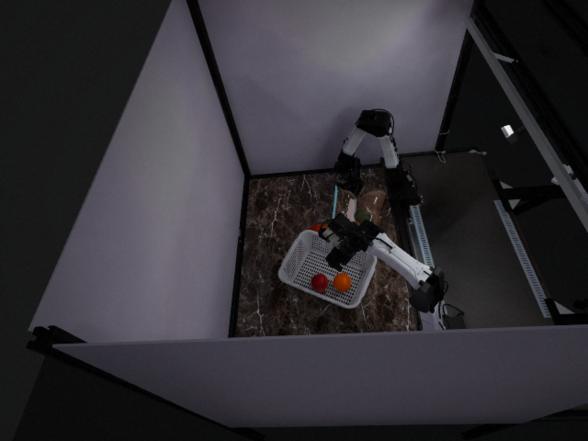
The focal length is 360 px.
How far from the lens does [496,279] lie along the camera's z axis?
1.438m

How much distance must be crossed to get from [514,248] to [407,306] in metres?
0.535

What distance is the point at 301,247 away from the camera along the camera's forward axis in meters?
1.570

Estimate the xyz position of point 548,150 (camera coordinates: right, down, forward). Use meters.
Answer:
(0.565, -0.156, 0.796)

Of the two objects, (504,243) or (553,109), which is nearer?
(553,109)

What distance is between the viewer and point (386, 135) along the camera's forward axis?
150.1 cm

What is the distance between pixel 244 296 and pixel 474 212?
1099 millimetres

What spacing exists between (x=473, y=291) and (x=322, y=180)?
0.867 meters

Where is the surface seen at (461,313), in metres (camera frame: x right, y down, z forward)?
(0.641, 0.357, 1.370)

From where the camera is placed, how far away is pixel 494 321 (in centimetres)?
134.5

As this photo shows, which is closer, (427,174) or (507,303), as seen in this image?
(507,303)

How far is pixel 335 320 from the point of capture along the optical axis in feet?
4.671

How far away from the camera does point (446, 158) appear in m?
1.845

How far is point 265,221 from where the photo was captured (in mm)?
1750

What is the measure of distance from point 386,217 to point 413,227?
0.132m

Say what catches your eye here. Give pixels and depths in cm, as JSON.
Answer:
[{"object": "grey plastic basket", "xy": [306, 241], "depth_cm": 158.6}]

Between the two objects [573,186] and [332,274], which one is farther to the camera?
[332,274]

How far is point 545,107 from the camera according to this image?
0.930 meters
